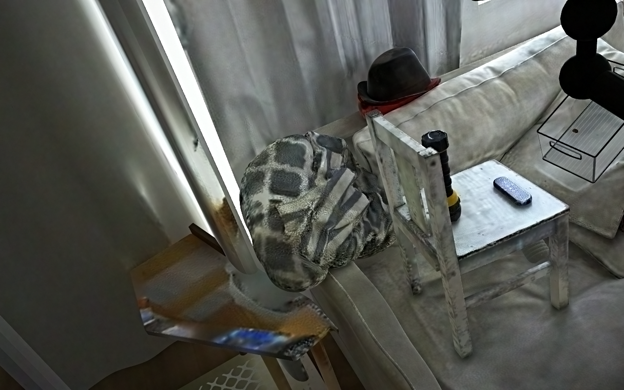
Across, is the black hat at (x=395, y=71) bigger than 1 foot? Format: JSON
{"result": false}
